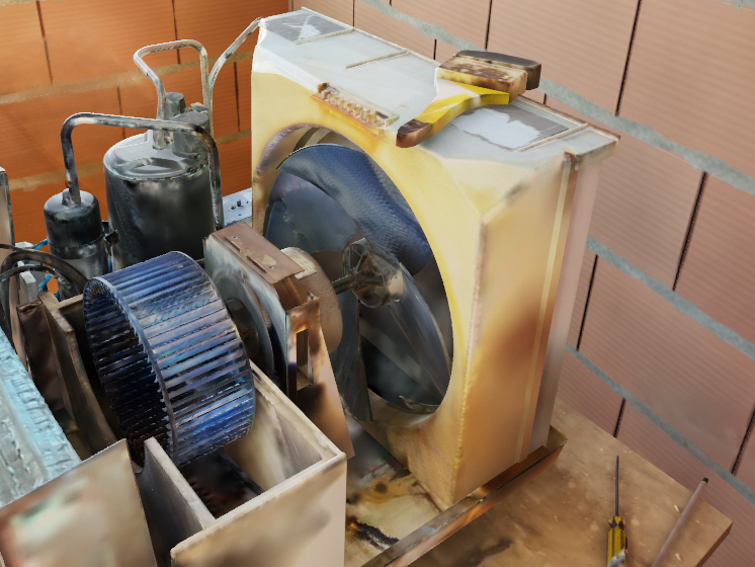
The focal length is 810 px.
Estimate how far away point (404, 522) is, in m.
0.742
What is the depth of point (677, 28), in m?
1.016
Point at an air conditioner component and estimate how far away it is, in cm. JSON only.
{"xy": [56, 509], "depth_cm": 46.3}
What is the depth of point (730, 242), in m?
1.022
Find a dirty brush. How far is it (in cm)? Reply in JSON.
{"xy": [462, 93], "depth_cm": 67.6}
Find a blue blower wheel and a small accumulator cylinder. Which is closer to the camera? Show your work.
Blue blower wheel: pixel (178, 319), depth ≈ 62.9 cm
Small accumulator cylinder: pixel (89, 254), depth ≈ 79.6 cm
Comparison: 62.9 < 79.6
Closer to the camera: blue blower wheel
